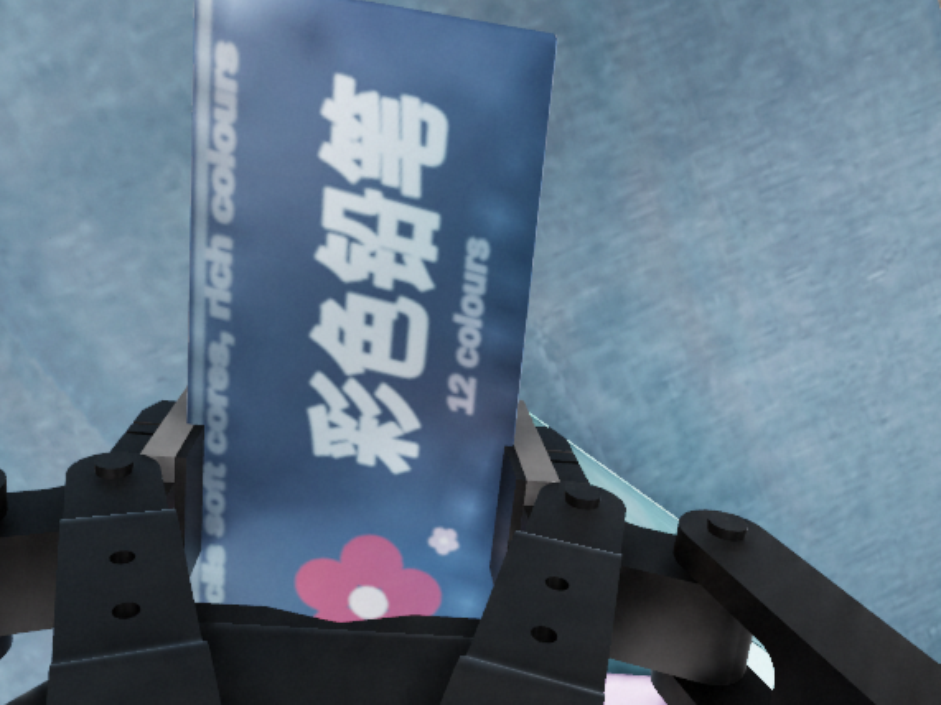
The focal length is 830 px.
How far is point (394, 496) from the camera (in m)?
0.135
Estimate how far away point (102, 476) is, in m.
0.109
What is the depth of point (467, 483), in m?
0.135
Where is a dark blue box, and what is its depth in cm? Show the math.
Location: (317, 427)
Edge pixels: (189, 288), (527, 325)
Apparent span = √((527 − 189)² + (325 − 288)²) = 340 px
Physical span ≈ 5.2 cm
Depth = focal length × physical span / apparent span = 830 × 5.2 / 340 = 12.7 cm
